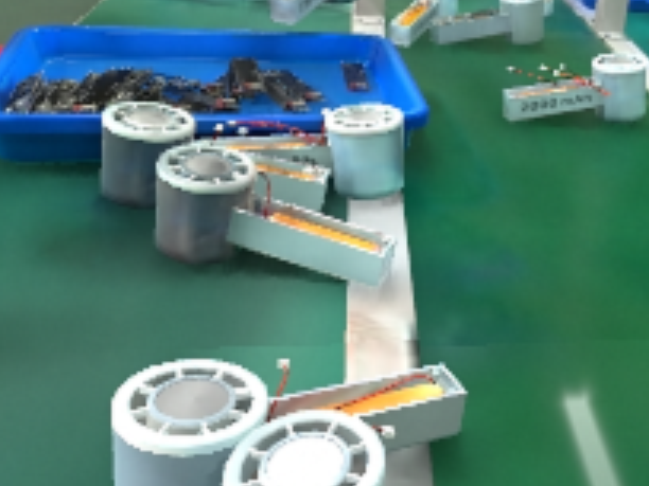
From the lens, the point at (23, 195) is about seventy-one centimetres away.
The distance between the camera and the point at (20, 277) comes out to sixty-one centimetres.
The point at (580, 223) and the point at (494, 176) sit about eleven centimetres from each other.
The estimated depth of the point at (103, 20) from the camera is one hundred twelve centimetres.
The range from the camera to the point at (494, 176) is seventy-five centimetres.
